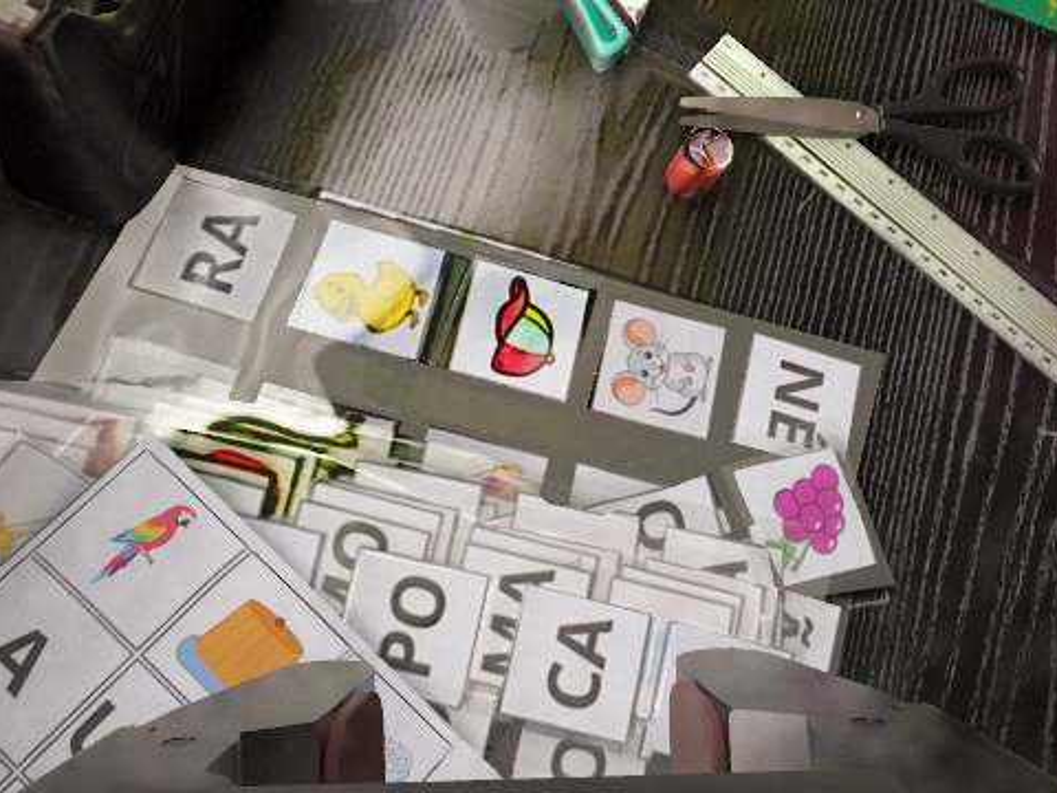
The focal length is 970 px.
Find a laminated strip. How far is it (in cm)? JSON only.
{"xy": [597, 366], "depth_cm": 39.8}
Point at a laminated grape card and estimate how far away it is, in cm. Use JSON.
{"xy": [813, 481], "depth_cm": 39.8}
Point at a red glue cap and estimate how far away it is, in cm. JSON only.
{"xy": [690, 175], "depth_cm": 40.5}
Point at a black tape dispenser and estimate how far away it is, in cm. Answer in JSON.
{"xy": [111, 144], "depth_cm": 34.2}
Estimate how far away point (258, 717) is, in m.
0.161
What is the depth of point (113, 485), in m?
0.345
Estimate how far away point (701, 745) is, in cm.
16.5
